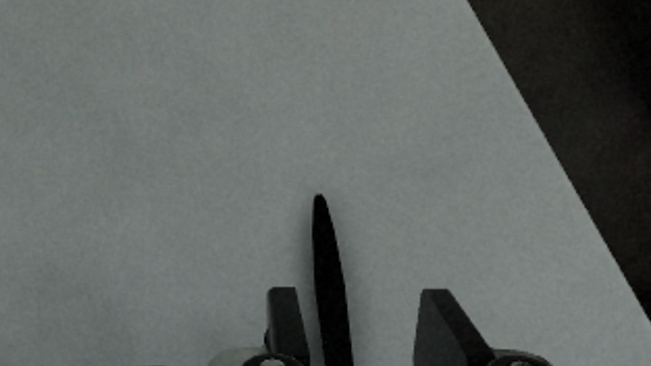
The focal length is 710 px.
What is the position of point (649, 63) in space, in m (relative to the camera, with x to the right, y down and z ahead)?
(0.466, -0.166, 1.137)

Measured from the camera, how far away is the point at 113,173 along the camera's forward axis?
0.714 feet

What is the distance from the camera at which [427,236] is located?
0.770 feet

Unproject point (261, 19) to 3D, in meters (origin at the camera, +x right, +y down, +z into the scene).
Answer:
(-0.020, -0.046, 0.212)

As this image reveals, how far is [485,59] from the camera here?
0.223m

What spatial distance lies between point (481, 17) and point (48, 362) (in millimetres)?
962

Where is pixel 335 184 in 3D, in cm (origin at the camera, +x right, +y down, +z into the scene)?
(0.2, 0.1, 22.7)

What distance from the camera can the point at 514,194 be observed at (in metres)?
0.234

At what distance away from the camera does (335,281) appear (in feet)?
0.748

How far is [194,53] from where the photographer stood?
0.212 metres

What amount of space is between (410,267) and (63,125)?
0.394ft

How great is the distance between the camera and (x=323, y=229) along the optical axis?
0.741ft

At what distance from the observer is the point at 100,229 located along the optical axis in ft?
0.727

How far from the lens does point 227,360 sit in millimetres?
132
